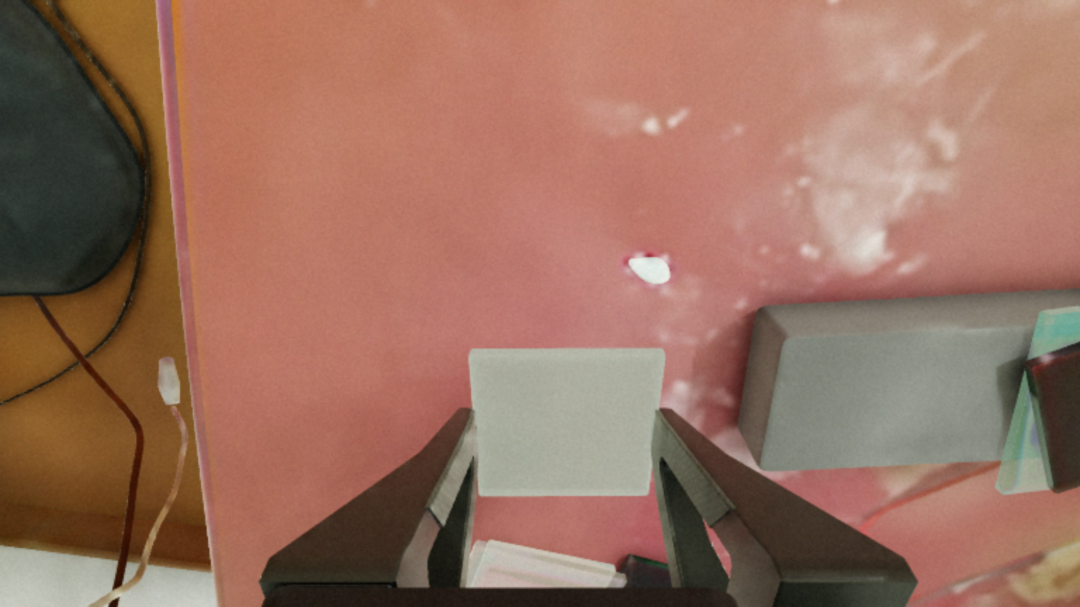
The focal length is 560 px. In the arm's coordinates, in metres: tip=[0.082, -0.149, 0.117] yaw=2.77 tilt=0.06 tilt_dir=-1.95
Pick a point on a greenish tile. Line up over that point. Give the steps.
Greenish tile: at (1020, 464)
Where the gripper would land: (560, 360)
Error right in the image ≈ 0.149 m
Error up in the image ≈ -0.025 m
Image right, in the arm's axes = (cos(yaw), sin(yaw)) = (cos(2.77), sin(2.77)) = (-0.932, 0.363)
Image up, in the arm's axes = (-sin(yaw), cos(yaw)) = (-0.363, -0.932)
Move = error right × image right + error up × image up = 0.149 × (-0.932, 0.363) + (-0.025) × (-0.363, -0.932) = (-0.130, 0.077) m
Target = tip + move = (0.082, -0.149) + (-0.130, 0.077) = (-0.048, -0.072) m
Length of the move = √((-0.130)² + 0.077²) = 0.151 m
Lined up to begin with (within 0.02 m)? 0.151 ≥ 0.02, so no
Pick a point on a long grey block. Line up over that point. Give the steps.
Long grey block: at (875, 374)
Where the gripper would land: (560, 360)
Error right in the image ≈ 0.096 m
Error up in the image ≈ 0.008 m (as if seen from straight overhead; perspective puts the point's pixel below the landing spot)
Image right, in the arm's axes = (cos(yaw), sin(yaw)) = (cos(2.77), sin(2.77)) = (-0.932, 0.363)
Image up, in the arm's axes = (-sin(yaw), cos(yaw)) = (-0.363, -0.932)
Move = error right × image right + error up × image up = 0.096 × (-0.932, 0.363) + 0.008 × (-0.363, -0.932) = (-0.092, 0.027) m
Target = tip + move = (0.082, -0.149) + (-0.092, 0.027) = (-0.010, -0.122) m
Length of the move = √((-0.092)² + 0.027²) = 0.096 m
Lined up to begin with (within 0.02 m)? 0.096 ≥ 0.02, so no
